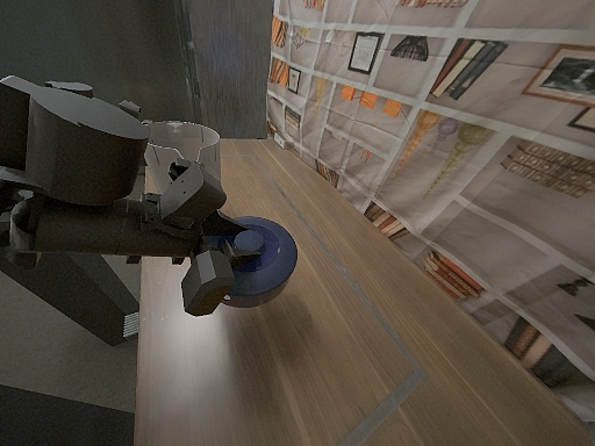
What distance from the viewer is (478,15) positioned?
1.330 ft

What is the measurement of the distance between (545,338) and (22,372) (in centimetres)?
192.3

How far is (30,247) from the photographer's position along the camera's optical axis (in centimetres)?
14.4

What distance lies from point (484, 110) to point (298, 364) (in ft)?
2.219

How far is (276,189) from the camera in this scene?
31.74 inches

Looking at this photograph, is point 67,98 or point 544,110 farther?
point 544,110

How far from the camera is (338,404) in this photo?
33.8cm

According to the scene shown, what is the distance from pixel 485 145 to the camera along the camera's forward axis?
44.7 centimetres

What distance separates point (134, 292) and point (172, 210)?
145.4 centimetres

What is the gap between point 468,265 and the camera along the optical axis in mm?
523

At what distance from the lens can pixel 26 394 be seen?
38.5 cm

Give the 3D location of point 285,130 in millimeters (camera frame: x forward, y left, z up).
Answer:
(1173, 75, 567)

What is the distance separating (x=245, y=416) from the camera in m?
0.306

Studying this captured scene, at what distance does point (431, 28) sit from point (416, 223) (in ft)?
1.651

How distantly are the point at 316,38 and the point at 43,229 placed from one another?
1.009 m

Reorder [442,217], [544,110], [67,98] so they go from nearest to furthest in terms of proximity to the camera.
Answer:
1. [67,98]
2. [544,110]
3. [442,217]

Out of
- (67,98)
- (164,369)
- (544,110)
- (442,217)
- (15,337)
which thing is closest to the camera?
(67,98)

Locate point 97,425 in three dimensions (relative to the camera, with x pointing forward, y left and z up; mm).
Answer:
(556, 582, -589)

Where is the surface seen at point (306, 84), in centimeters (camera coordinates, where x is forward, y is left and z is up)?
(87.3, -4.0, 63.4)

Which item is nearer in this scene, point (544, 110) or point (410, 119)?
point (544, 110)

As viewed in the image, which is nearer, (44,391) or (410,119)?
(410,119)

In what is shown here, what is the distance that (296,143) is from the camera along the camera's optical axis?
3.594 ft

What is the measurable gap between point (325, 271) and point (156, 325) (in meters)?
0.401
